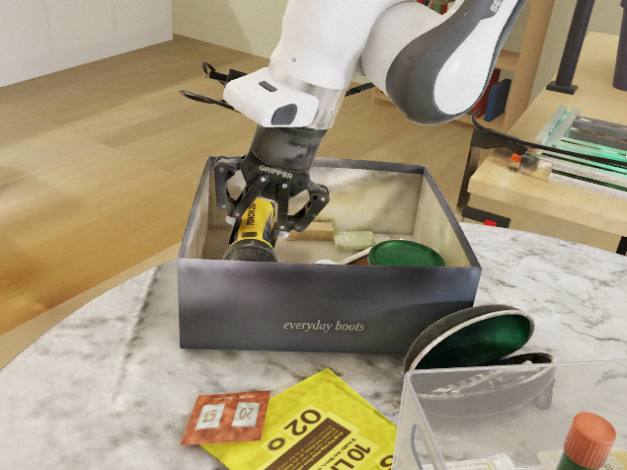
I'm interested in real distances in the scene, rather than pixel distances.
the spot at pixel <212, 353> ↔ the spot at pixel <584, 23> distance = 108.5 cm.
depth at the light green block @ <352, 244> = 86.0 cm.
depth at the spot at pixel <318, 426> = 58.2 cm.
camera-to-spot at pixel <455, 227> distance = 72.0 cm.
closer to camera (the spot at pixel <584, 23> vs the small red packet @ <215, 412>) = The small red packet @ <215, 412>.
